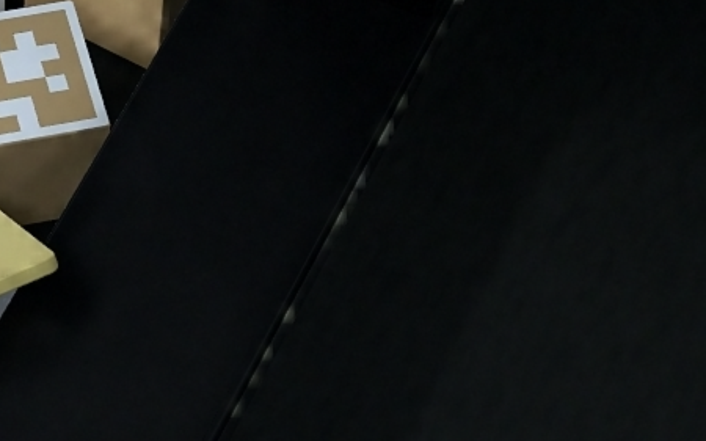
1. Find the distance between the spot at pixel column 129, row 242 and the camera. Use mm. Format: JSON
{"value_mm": 1016}
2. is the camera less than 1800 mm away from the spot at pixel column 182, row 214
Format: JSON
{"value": true}
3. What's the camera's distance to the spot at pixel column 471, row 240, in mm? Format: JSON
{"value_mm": 1129}
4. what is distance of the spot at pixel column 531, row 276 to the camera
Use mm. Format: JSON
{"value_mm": 1124}
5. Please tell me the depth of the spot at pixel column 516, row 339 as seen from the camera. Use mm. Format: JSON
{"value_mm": 1109}
